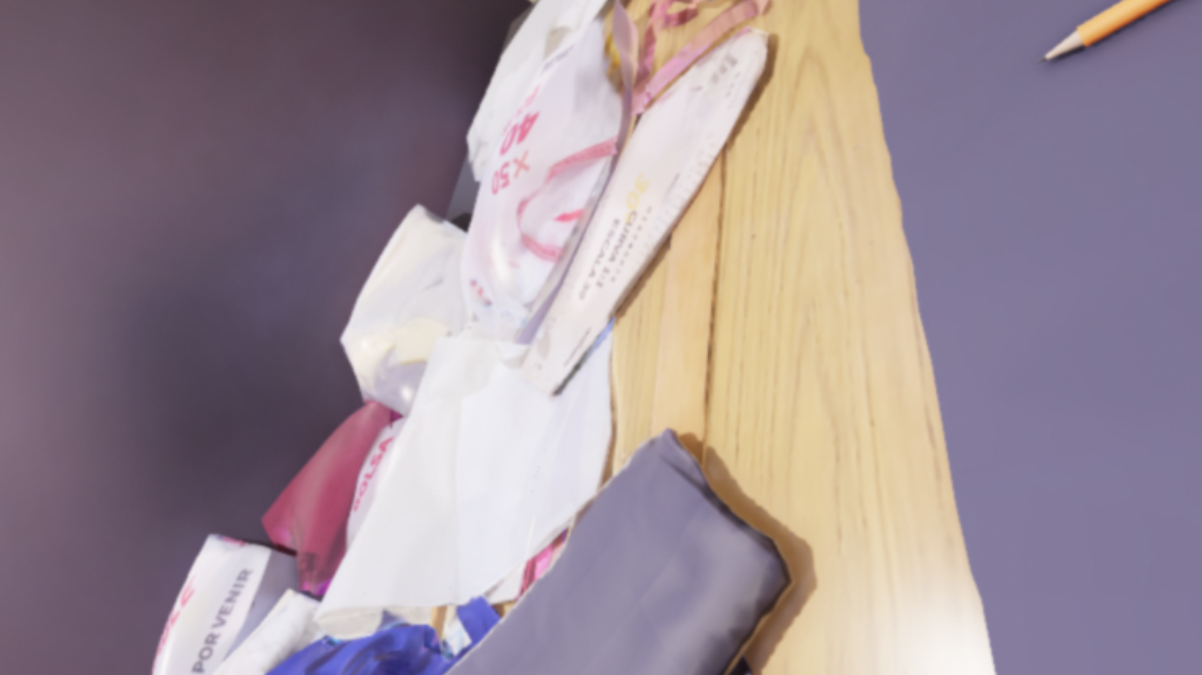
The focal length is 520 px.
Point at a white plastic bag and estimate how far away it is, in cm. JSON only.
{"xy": [583, 84], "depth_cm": 59.1}
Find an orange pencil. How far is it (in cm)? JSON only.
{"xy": [1147, 0], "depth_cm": 19.2}
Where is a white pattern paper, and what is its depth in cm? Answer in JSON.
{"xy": [515, 437], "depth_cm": 51.3}
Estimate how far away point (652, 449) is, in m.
0.327
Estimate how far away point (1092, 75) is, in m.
0.204
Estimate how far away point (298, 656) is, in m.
0.480
